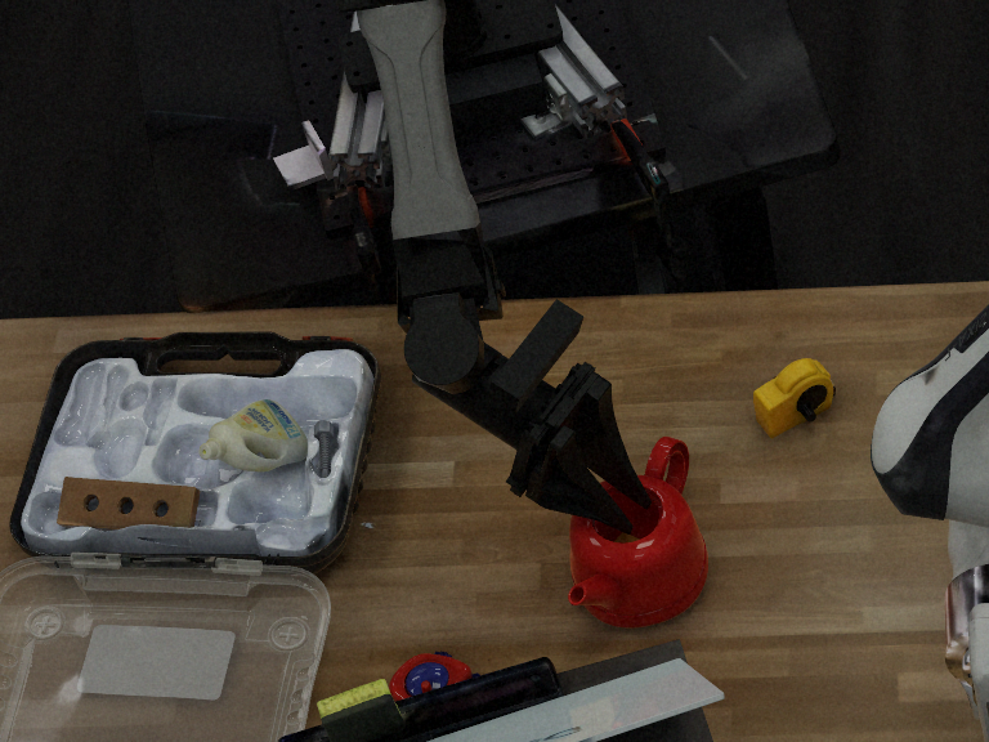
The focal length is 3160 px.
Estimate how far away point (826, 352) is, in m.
2.680
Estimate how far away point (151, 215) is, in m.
3.882
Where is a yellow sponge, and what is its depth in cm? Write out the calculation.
Location: (340, 722)
Edge pixels: (323, 727), (395, 703)
Apparent span = √((395 - 323)² + (727 - 703)²) = 76 px
True span ≈ 5.3 cm
Depth = focal length × true span / apparent span = 3160 × 5.3 / 76 = 220.4 cm
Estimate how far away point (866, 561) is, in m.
2.539
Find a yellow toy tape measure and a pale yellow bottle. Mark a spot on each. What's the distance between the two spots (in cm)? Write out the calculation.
Yellow toy tape measure: pixel (792, 392), depth ≈ 260.1 cm
Pale yellow bottle: pixel (289, 446), depth ≈ 262.1 cm
Offset in the image plane ≈ 41.9 cm
Depth offset = 262.1 - 260.1 = 2.0 cm
Distance = √(offset in the image plane² + depth offset²) = √(41.9² + 2.0²) = 41.9 cm
